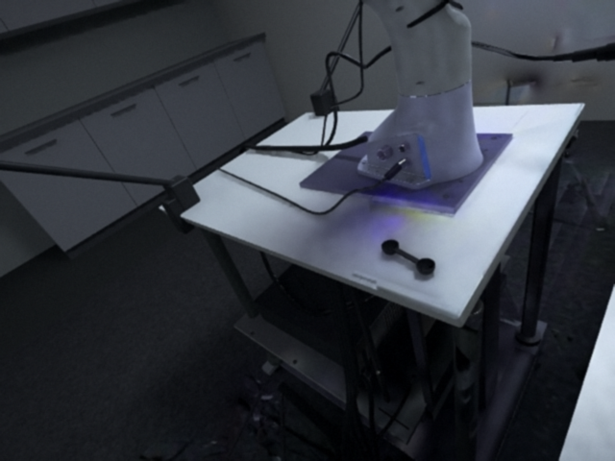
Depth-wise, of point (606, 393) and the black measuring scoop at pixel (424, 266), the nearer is point (606, 393).
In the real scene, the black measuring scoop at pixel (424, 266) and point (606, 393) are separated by 20.6 centimetres, point to point.
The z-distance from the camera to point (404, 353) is 86.3 centimetres.
